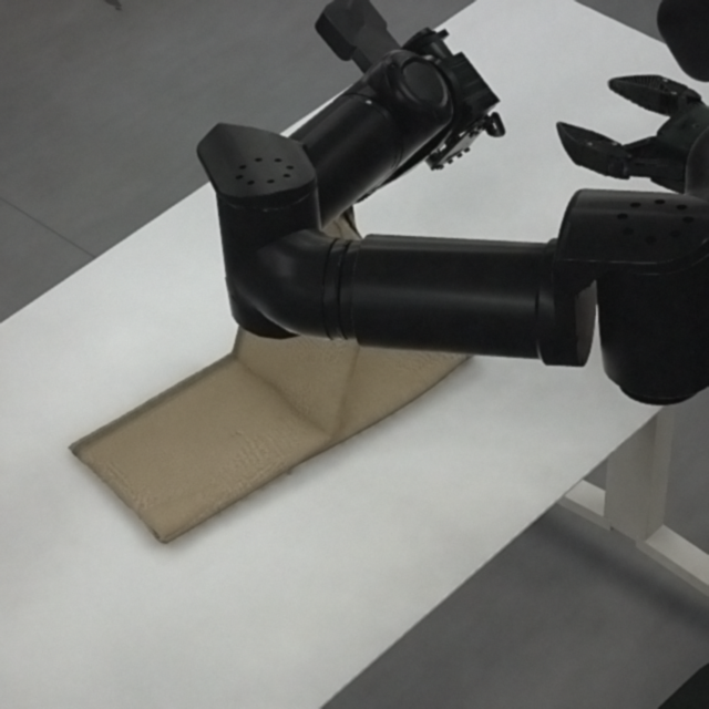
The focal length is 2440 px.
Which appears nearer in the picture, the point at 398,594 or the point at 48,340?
the point at 398,594

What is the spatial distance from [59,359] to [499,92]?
0.647m

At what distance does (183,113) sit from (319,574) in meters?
1.959

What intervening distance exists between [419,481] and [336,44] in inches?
17.59

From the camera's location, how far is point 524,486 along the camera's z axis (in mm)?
2359

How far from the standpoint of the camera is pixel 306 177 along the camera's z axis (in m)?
1.816

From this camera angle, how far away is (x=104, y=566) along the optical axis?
2.291 metres

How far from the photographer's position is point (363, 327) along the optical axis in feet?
5.828

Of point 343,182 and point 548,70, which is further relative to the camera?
point 548,70

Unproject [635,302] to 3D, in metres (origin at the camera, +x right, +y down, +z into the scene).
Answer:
(0.196, -0.036, 1.704)

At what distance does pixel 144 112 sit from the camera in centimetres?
412.9

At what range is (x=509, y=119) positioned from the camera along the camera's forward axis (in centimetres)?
278.5

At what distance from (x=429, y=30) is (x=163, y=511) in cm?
53.0

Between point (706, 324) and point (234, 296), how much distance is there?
36.5 cm

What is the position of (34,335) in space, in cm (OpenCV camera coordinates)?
(-33.1, -2.0, 252.9)

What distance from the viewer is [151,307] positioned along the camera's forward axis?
8.391 ft

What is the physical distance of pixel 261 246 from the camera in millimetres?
1816

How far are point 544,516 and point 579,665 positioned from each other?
0.891ft

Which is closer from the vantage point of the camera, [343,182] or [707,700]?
[343,182]

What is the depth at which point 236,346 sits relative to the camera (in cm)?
246.5

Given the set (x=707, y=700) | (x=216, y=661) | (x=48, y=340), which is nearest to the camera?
(x=216, y=661)

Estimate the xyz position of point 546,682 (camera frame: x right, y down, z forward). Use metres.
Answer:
(0.251, 0.429, 3.190)

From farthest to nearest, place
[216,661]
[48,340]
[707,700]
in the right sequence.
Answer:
[707,700]
[48,340]
[216,661]
